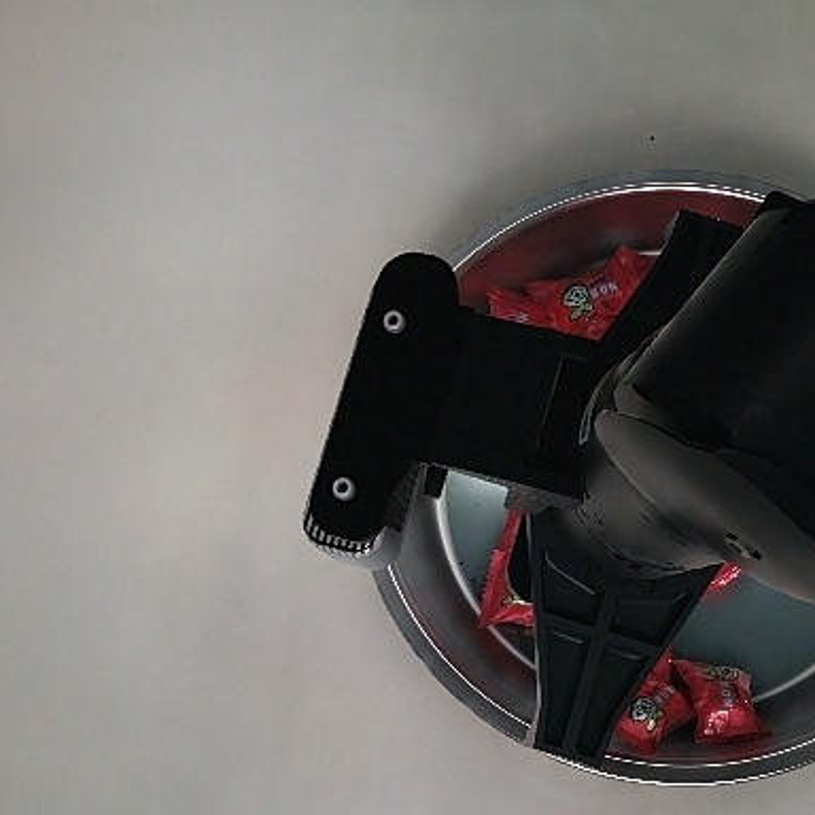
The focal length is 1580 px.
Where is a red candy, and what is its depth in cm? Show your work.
Position in the image: (733, 722)
Edge pixels: (714, 666), (736, 742)
Apparent size = √((736 - 714)² + (742 - 666)²) = 79 px
Real size ≈ 2.7 cm
Depth = focal length × real size / apparent size = 1580 × 2.7 / 79 = 54.0 cm
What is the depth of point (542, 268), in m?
0.630
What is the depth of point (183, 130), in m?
0.678
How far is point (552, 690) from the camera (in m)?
0.446
